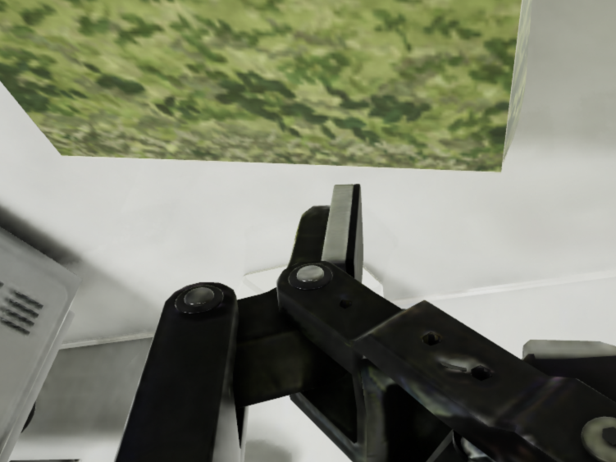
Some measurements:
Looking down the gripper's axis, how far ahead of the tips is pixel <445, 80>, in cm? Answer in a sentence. Depth-wise, along the approach, pixel <445, 80> lies in front of the fingers by 11.5 cm.
